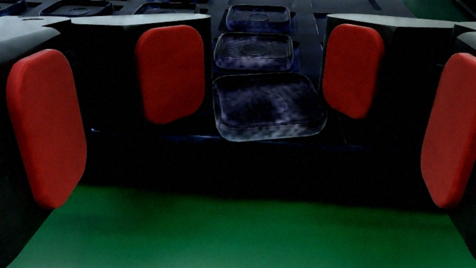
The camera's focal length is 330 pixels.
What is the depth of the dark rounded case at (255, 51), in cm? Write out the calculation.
Real size ≈ 4.8 cm
Edges: (214, 50), (293, 53)
Apparent size = √((293 − 214)² + (53 − 50)²) = 79 px
Distance from the camera = focal length × real size / apparent size = 330 × 4.8 / 79 = 20.1 cm
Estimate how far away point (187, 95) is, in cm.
13.0
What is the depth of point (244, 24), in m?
0.245
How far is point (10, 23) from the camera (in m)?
0.092
